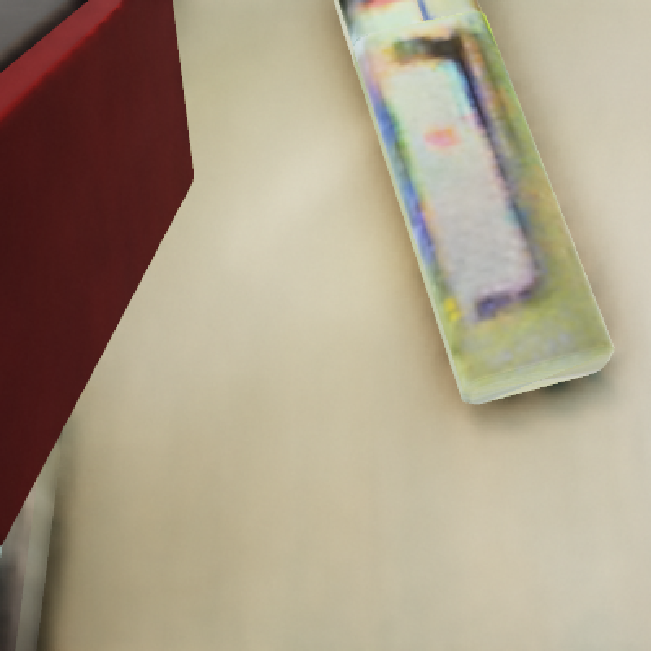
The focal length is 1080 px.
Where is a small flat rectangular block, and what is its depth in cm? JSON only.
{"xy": [497, 200], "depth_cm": 18.2}
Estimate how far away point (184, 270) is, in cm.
18.8
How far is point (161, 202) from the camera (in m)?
0.096
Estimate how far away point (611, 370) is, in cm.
18.2
